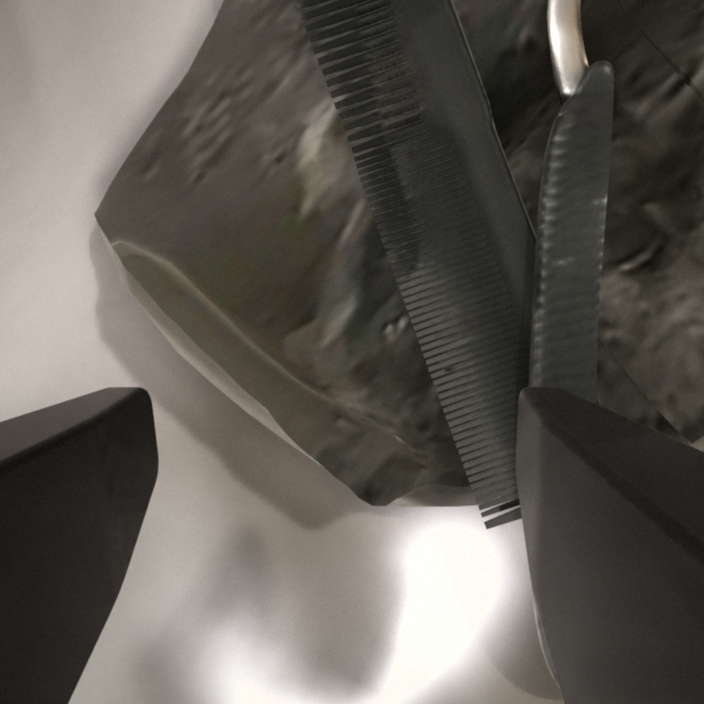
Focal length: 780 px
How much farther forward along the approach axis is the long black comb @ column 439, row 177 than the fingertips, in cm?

Estimated 9.1 cm.

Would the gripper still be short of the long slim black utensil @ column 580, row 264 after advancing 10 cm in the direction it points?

No.

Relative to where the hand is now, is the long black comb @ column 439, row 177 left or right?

Right, judging by the image.

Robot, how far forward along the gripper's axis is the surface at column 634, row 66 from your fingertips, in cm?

The surface at column 634, row 66: 9.3 cm.

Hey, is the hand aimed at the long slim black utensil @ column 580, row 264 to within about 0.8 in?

No.

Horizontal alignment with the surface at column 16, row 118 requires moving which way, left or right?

The surface at column 16, row 118? left.

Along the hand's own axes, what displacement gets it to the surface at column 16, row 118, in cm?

Go 7.9 cm to the left, 2.7 cm up and 10.2 cm forward.

